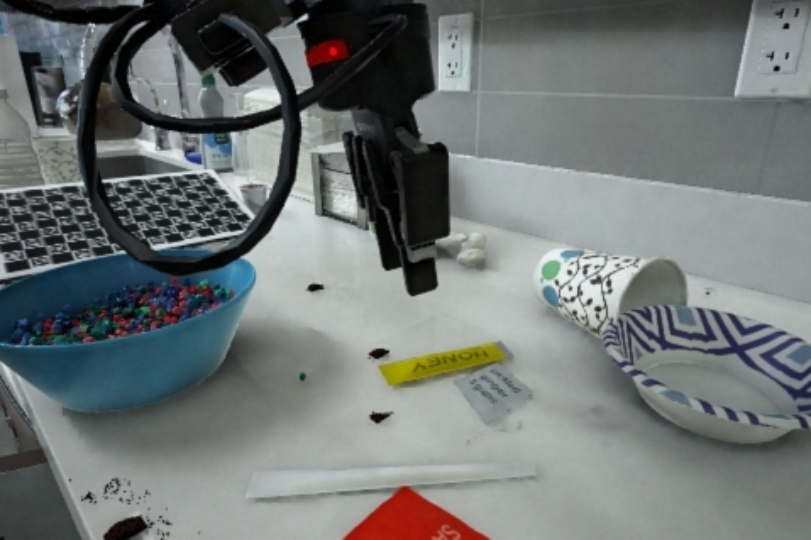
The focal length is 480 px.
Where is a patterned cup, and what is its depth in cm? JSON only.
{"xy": [588, 280], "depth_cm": 40.6}
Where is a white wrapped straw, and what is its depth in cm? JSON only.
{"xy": [344, 476], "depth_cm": 26.6}
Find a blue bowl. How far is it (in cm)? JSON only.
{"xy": [109, 374], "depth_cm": 29.7}
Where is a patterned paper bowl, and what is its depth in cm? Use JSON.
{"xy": [708, 368], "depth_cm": 38.5}
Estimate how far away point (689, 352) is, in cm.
39.3
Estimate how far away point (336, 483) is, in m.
0.263
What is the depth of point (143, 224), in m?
0.653
